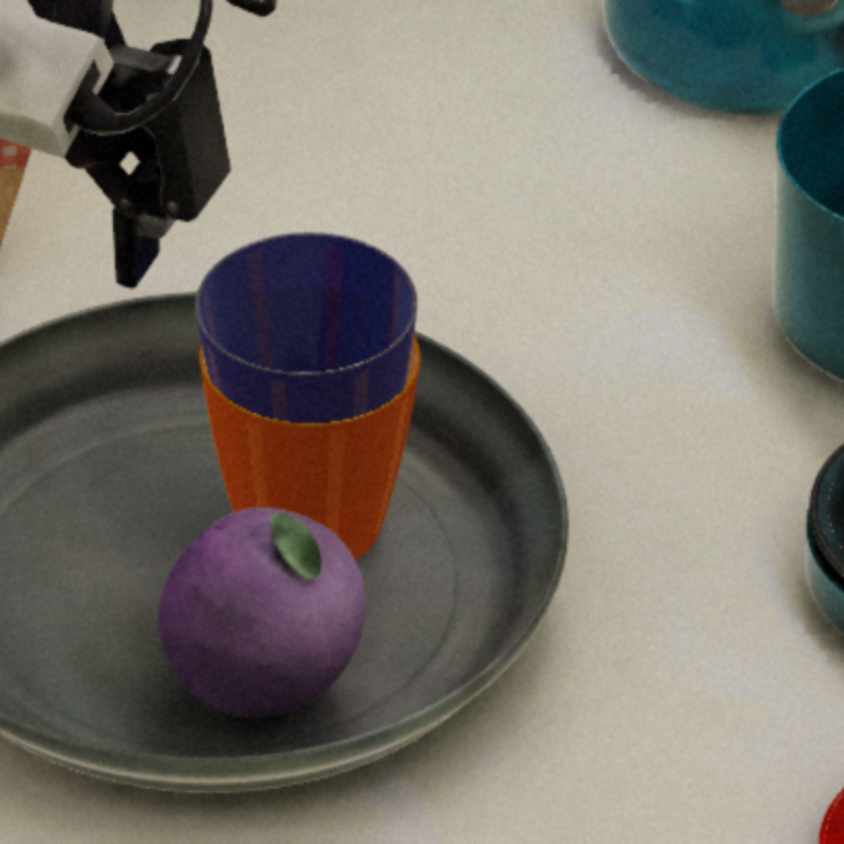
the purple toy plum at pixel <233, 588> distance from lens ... 1.8 meters
